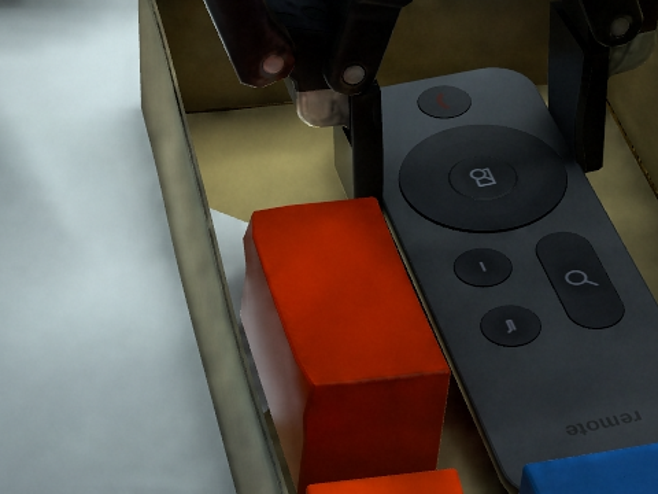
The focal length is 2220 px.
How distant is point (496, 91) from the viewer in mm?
540

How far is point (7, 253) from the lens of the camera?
1.676 ft

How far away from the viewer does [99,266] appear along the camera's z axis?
0.51 meters

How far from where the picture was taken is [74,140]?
21.56 inches

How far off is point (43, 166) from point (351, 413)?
13.6 centimetres

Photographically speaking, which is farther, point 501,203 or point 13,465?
point 501,203

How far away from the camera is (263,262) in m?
0.46

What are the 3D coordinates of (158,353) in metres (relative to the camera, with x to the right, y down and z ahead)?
(-0.037, 0.023, 0.486)

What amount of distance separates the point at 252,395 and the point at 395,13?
105 millimetres

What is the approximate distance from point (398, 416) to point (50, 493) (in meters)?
0.07

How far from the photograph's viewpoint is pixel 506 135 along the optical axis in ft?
1.73

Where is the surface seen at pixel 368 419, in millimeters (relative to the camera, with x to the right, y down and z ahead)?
(8, 34, 438)

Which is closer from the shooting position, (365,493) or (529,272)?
(365,493)

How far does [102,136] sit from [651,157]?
135 millimetres

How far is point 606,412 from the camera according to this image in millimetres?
457

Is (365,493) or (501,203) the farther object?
(501,203)

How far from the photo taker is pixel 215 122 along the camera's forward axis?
0.55 metres
